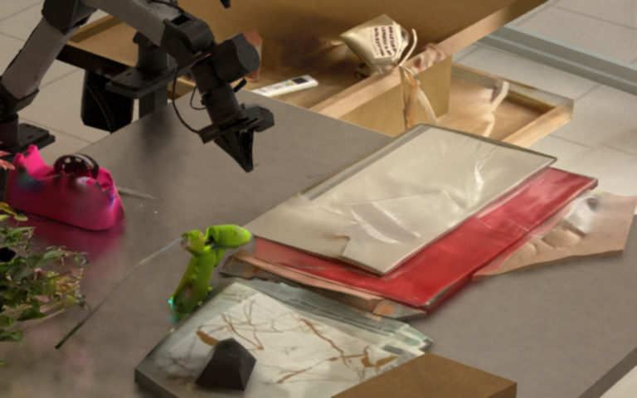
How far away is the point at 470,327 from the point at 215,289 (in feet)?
1.425

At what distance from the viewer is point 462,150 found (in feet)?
14.947

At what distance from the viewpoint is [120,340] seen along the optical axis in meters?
3.903

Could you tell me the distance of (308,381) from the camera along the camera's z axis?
3777mm

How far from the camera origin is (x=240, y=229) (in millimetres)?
4015

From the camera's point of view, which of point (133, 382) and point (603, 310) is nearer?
point (133, 382)

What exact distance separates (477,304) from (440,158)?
1.776ft

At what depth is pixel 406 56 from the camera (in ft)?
18.141

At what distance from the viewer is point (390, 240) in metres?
4.203

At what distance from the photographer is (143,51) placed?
480.0cm

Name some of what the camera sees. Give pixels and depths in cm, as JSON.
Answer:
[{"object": "white board", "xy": [362, 204], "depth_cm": 434.1}, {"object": "green glue gun", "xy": [191, 281], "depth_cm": 396.9}, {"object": "ribbon", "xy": [423, 99], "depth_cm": 568.5}, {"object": "artificial flowers", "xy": [31, 277], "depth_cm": 395.6}, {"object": "black faceted block", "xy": [231, 368], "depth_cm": 373.9}, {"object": "pink tape dispenser", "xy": [47, 185], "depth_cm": 426.2}]

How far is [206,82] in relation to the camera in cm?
415.5

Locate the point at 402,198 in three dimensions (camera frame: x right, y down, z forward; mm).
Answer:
(155, -1, 4362)

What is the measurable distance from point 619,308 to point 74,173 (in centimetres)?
100.5

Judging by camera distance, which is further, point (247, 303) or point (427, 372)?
point (247, 303)

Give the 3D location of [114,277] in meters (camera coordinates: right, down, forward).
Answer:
(-0.352, 0.135, 4.094)

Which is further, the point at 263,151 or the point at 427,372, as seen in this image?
the point at 263,151

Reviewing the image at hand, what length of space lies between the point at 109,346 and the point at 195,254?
21.5cm
